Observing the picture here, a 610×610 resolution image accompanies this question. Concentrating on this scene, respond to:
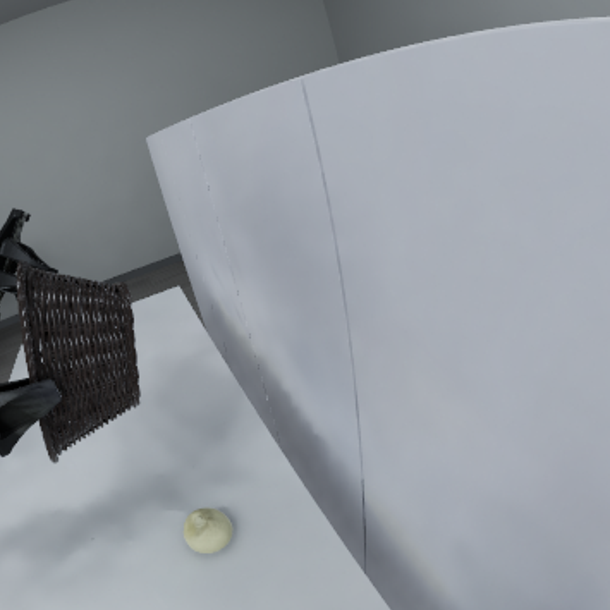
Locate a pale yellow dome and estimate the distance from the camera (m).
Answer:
[210, 530], 0.418 m

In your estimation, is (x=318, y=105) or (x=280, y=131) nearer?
(x=318, y=105)

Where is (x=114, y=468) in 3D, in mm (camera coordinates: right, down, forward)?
(-306, 280, 561)

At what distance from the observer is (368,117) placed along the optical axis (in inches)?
8.80

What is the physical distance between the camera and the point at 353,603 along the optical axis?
1.136 feet

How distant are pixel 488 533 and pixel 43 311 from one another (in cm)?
41.3

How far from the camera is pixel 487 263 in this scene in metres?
0.189

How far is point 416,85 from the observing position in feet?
0.580

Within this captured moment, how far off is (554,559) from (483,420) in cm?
11.6

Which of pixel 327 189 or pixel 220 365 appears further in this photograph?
pixel 220 365

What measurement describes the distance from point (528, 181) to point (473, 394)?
0.140m

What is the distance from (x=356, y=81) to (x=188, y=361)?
2.355 feet

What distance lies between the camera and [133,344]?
348 mm

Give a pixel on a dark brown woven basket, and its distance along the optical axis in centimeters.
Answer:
(95,363), 32.0 centimeters

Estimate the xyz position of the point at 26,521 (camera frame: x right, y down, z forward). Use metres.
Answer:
(-0.427, 0.366, 0.451)

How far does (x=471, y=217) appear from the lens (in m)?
0.187

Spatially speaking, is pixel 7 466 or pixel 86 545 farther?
pixel 7 466

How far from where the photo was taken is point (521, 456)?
0.205 m

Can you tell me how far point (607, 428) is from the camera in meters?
0.143
